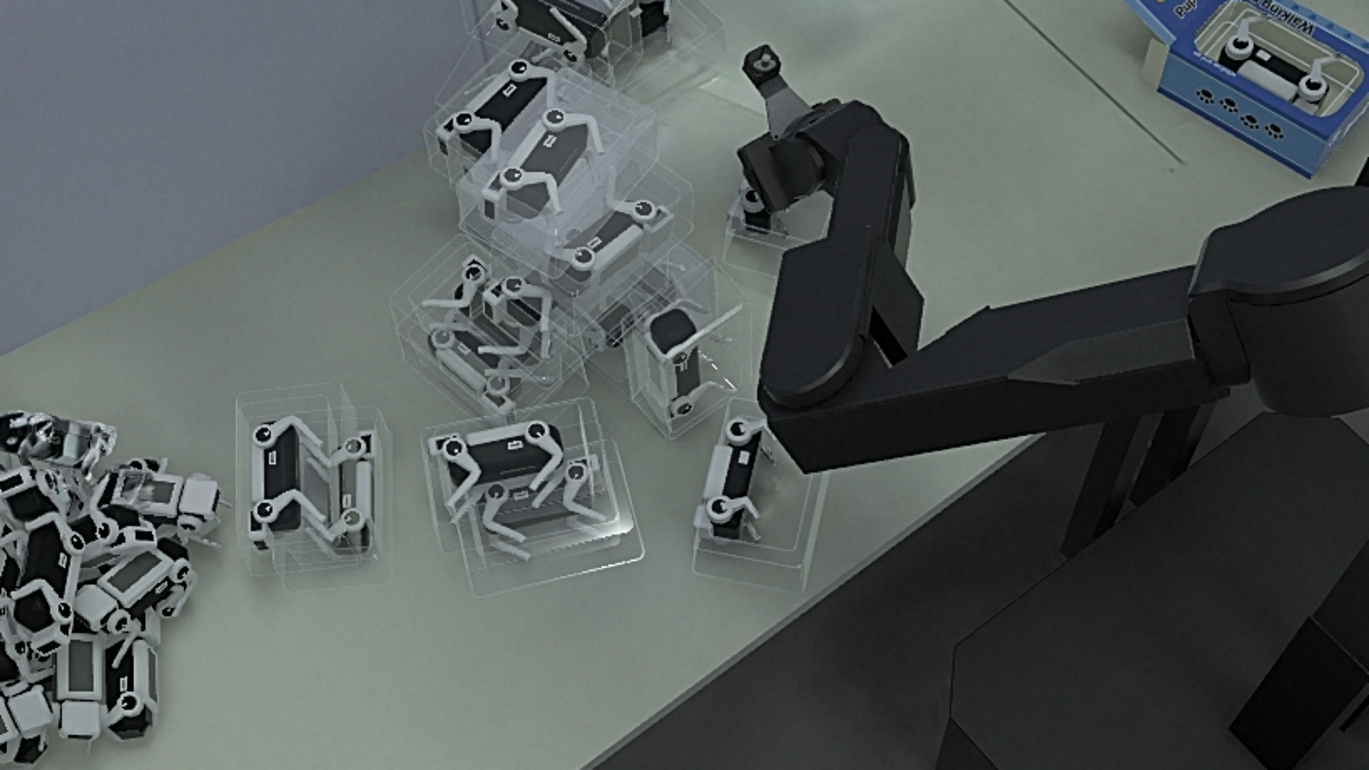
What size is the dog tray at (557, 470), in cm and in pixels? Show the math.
True size ≈ 16.2 cm
Opposite edges: (427, 492), (606, 458)
Apparent size = √((606 - 427)² + (492 - 458)²) = 182 px
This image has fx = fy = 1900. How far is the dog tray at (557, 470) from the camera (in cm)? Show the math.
Depth = focal length · true size / apparent size = 1900 · 16.2 / 182 = 169.1 cm
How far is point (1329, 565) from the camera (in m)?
2.197
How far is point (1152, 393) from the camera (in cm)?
130.6
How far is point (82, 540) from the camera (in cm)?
171.2
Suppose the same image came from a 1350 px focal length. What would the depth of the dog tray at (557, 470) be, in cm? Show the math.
Depth = focal length · true size / apparent size = 1350 · 16.2 / 182 = 120.2 cm
